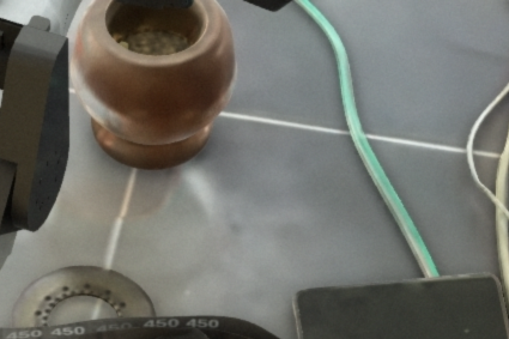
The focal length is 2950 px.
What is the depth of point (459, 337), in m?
2.01
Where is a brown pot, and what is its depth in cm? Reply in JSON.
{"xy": [139, 108], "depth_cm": 204.9}
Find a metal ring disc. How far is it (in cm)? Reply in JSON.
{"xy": [34, 295], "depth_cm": 204.1}
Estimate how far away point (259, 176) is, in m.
2.12
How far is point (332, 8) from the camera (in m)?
2.22
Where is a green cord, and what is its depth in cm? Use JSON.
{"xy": [393, 206], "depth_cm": 209.2}
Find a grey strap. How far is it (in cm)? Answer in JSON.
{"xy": [67, 330], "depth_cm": 201.6}
